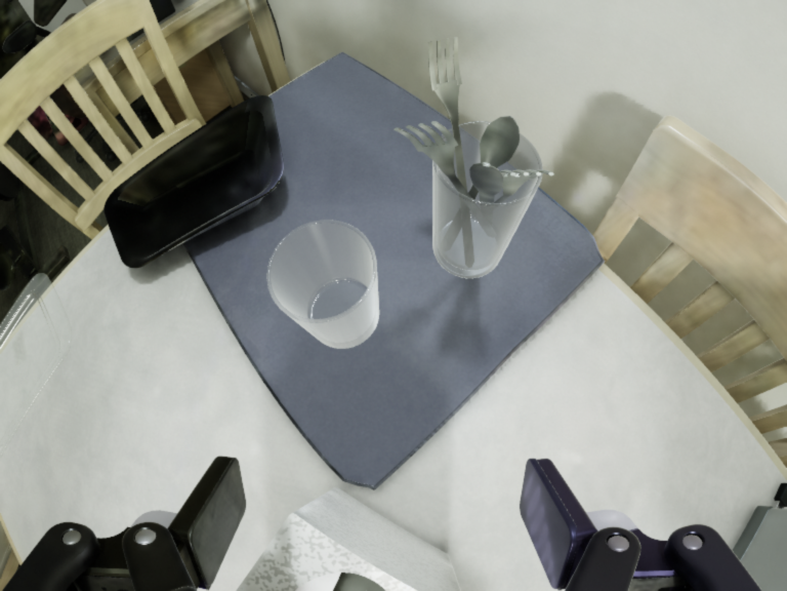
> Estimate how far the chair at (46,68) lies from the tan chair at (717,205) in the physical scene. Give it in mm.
Just about 1010 millimetres.
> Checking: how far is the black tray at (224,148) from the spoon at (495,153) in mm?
The distance is about 307 millimetres.
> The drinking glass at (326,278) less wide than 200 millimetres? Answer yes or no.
yes
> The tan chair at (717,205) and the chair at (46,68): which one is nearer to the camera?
I'd say the tan chair.
